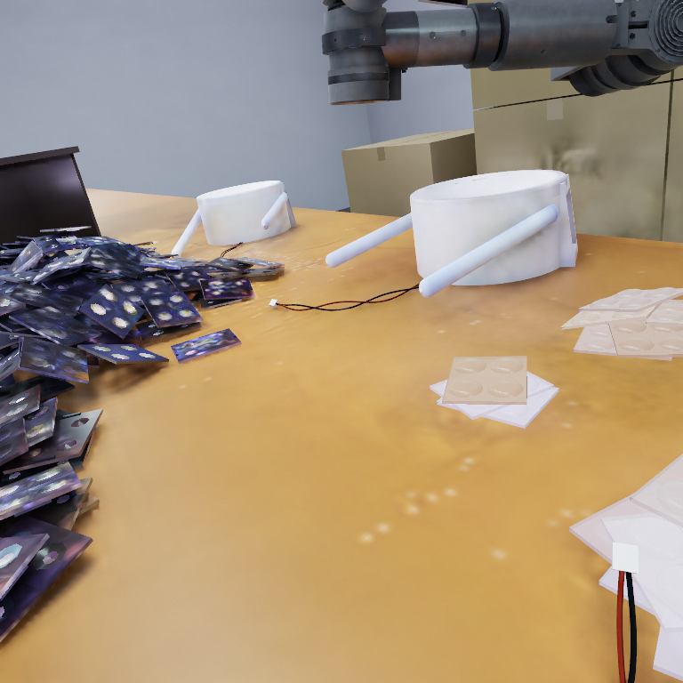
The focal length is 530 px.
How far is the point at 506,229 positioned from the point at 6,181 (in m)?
0.663

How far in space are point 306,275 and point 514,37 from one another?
0.951ft

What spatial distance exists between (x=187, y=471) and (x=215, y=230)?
0.426 meters

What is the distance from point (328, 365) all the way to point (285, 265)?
0.215 m

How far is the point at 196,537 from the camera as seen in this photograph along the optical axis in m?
0.156

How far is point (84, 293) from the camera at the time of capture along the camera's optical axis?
1.119 ft

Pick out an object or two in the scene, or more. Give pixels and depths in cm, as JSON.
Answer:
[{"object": "dark blue square panel", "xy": [120, 352], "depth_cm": 27.2}, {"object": "white plastic housing", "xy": [483, 233], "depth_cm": 30.3}, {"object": "thin square sheet", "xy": [471, 373], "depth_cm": 20.1}]

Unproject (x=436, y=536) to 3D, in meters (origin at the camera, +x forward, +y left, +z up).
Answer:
(0.140, -0.025, -0.052)

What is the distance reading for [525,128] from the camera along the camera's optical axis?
148.8cm

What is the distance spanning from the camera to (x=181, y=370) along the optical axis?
0.274 metres

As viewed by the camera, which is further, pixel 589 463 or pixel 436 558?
pixel 589 463

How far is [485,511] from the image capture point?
0.479 ft

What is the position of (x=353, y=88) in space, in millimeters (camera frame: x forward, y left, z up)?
(468, -11, 224)

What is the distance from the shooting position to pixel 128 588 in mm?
142

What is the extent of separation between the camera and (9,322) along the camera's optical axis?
0.276 metres

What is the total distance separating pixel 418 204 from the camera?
1.069ft

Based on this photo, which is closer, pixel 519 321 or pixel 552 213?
pixel 519 321

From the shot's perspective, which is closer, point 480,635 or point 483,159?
point 480,635
